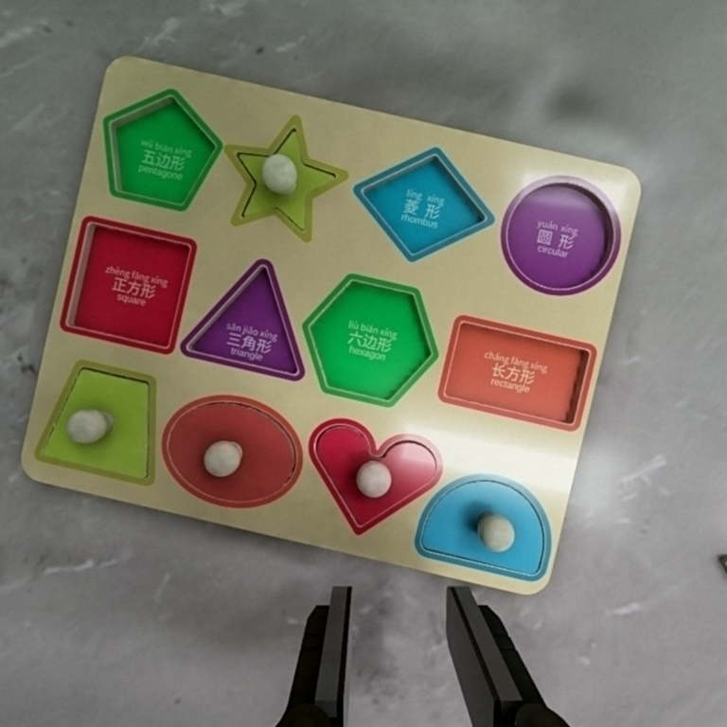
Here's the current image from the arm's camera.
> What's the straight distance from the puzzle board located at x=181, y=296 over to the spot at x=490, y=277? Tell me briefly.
approx 0.127 metres
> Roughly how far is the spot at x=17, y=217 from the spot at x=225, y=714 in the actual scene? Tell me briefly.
Somewhere around 0.234 metres.
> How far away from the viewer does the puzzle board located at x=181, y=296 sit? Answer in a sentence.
It's about 0.128 metres away.
